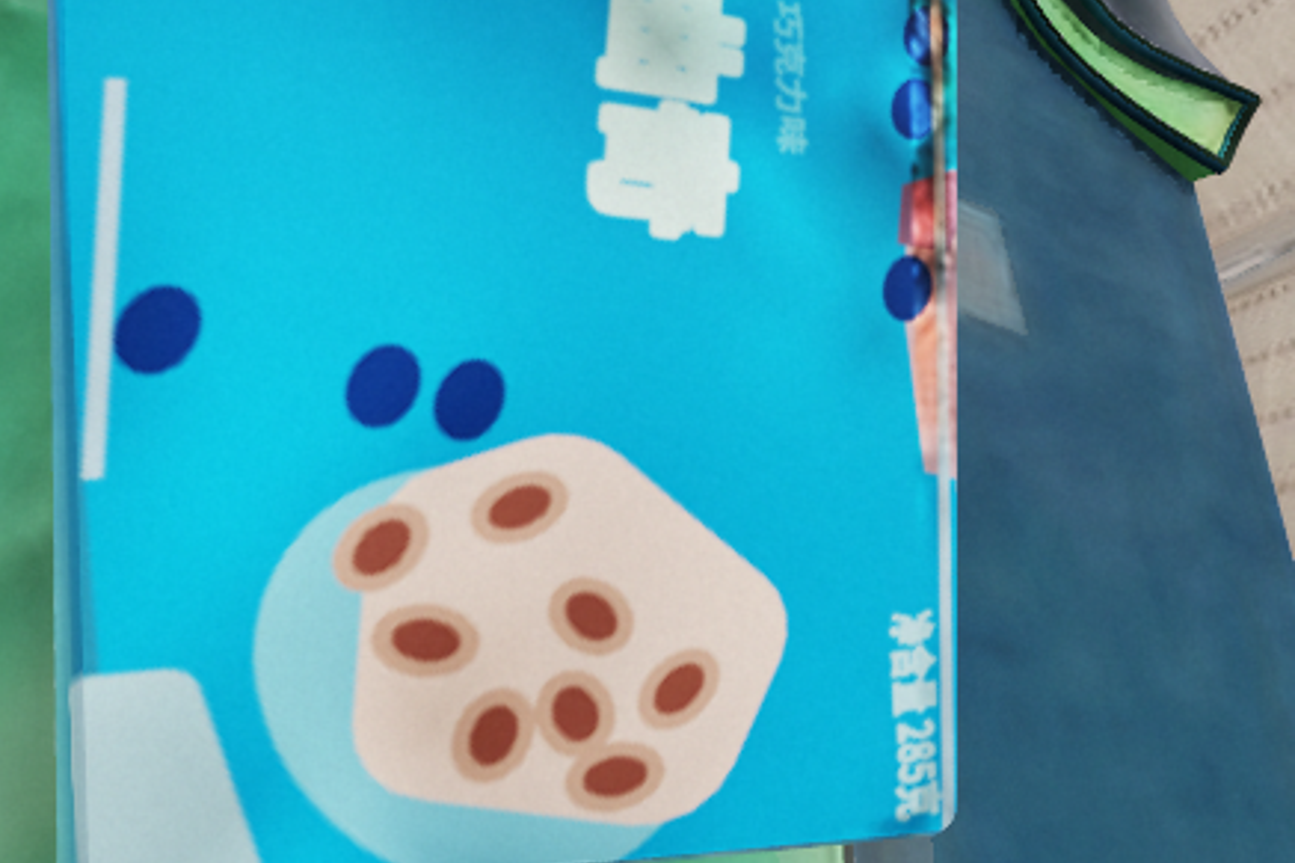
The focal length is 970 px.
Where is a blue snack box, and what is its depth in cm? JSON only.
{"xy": [457, 410], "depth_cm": 13.6}
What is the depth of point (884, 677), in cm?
16.1
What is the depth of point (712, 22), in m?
0.157
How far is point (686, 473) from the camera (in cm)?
14.9
